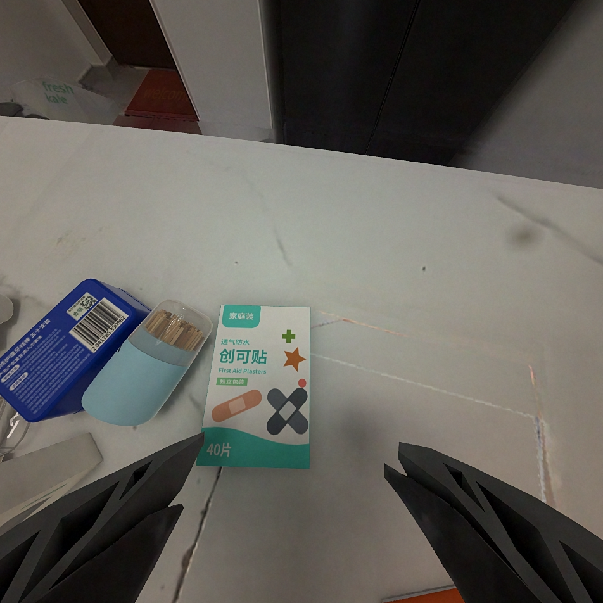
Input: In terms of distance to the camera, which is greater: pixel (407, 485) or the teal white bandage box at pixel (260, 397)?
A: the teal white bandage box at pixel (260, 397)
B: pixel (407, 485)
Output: A
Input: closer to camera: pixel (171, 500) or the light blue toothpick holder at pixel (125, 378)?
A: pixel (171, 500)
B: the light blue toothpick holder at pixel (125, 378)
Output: A
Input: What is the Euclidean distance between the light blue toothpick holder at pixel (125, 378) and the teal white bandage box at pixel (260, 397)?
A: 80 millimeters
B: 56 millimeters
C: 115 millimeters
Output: A
